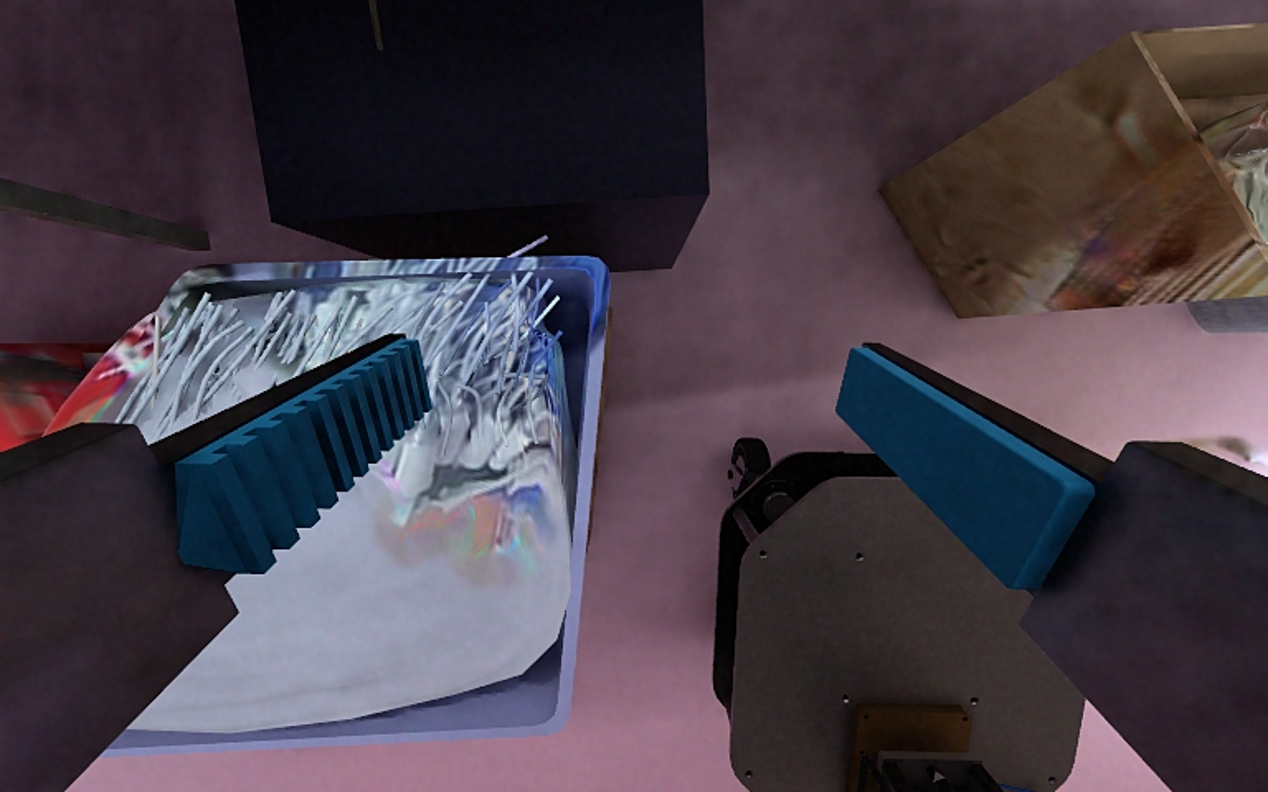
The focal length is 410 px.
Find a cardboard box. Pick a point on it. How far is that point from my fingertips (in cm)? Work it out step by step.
Where the fingertips would meet: pixel (634, 376), depth ~ 9.1 cm
Cardboard box: pixel (1019, 235), depth ~ 69.7 cm
Forward = object depth - fingertip depth = 69.7 - 9.1 = 60.6 cm
Right of the fingertips ~ 65.1 cm
Down from the fingertips ~ -26.8 cm
Distance = sqrt(forward**2 + right**2 + down**2) = sqrt(60.6**2 + 65.1**2 + (-26.8)**2) = 92.9 cm
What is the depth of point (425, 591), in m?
0.455
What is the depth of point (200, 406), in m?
0.433
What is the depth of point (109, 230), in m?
0.757
